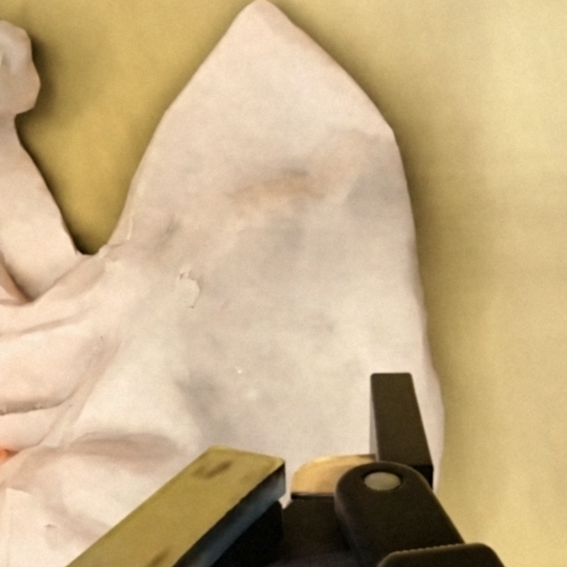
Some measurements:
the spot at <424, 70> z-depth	243 millimeters
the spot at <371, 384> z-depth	161 millimeters
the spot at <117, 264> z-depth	230 millimeters
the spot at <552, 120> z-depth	245 millimeters
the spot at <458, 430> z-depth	270 millimeters
